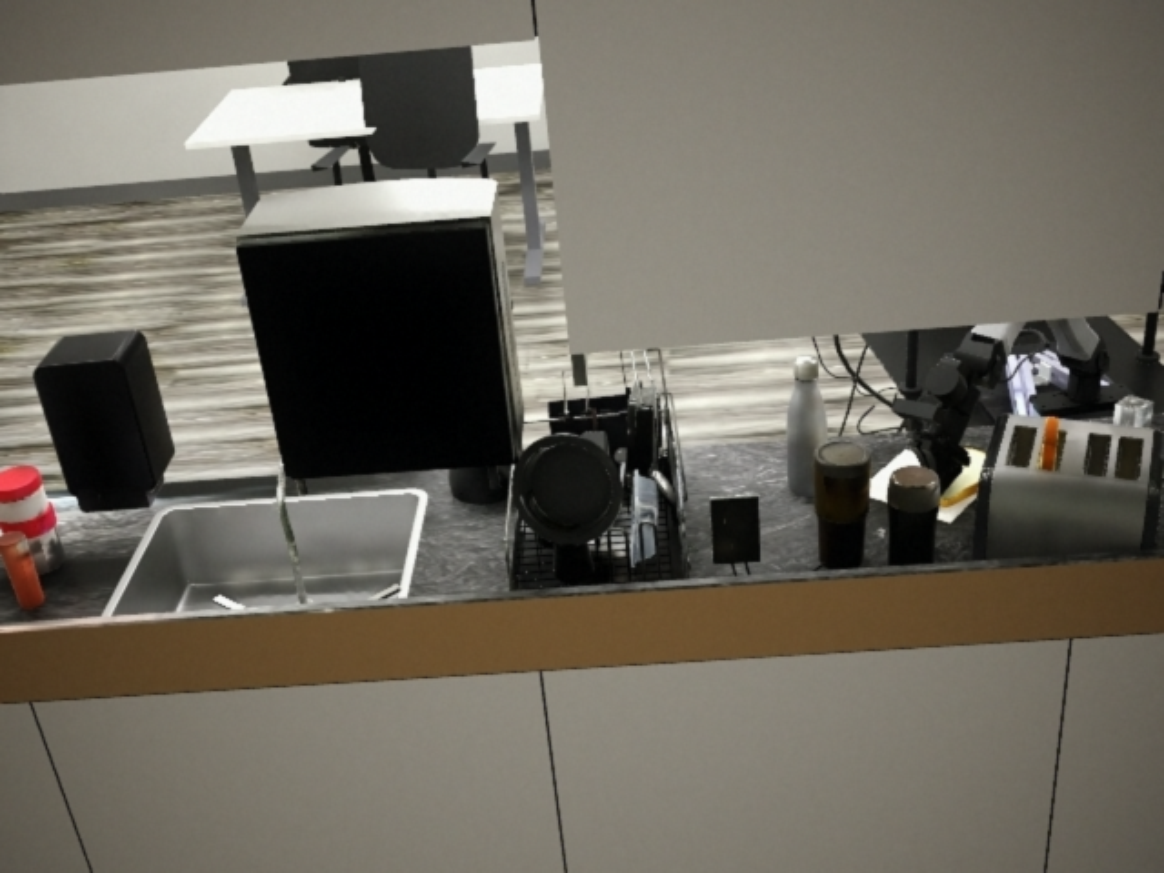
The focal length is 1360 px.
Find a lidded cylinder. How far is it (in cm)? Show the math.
Pixel: (908, 508)
Edges: (887, 515), (938, 515)
Apparent size = 938 - 887 = 51 px
Physical size: about 7.7 cm
Distance from the camera = focal length * physical size / apparent size = 1360 * 7.7 / 51 = 205.3 cm
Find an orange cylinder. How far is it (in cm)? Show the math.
Pixel: (31, 592)
Edges: (9, 531), (32, 609)
Apparent size = sqrt((32 - 9)^2 + (609 - 531)^2) = 81 px
Physical size: about 14.3 cm
Distance from the camera = focal length * physical size / apparent size = 1360 * 14.3 / 81 = 240.1 cm
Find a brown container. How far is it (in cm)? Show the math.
Pixel: (852, 497)
Edges: (817, 518), (865, 518)
Apparent size = 865 - 817 = 48 px
Physical size: about 7.6 cm
Distance from the camera = focal length * physical size / apparent size = 1360 * 7.6 / 48 = 215.3 cm
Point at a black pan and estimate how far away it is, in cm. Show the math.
Pixel: (568, 484)
Edges: (566, 432), (566, 545)
Apparent size = 545 - 432 = 113 px
Physical size: about 18.2 cm
Distance from the camera = focal length * physical size / apparent size = 1360 * 18.2 / 113 = 219.0 cm
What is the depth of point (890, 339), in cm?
322.9
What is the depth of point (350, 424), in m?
1.93
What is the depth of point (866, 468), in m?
2.13
